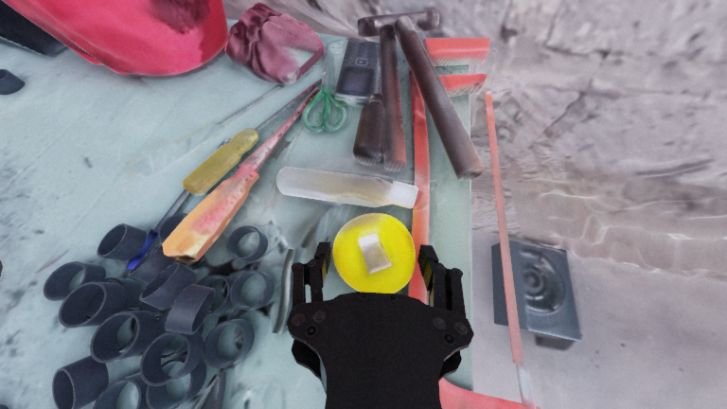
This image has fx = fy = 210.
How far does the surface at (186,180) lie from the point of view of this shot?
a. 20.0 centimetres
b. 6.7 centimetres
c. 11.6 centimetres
a. 20.0 centimetres
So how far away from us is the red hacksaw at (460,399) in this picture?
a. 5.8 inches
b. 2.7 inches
a. 5.8 inches
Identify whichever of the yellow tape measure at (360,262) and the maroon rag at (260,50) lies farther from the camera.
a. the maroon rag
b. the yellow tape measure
a. the maroon rag
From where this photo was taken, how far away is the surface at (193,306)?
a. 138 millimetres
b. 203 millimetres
a. 138 millimetres
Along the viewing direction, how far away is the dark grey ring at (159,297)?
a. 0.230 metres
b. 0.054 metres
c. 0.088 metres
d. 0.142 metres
d. 0.142 metres
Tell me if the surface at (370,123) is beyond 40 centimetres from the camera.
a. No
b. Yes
a. No
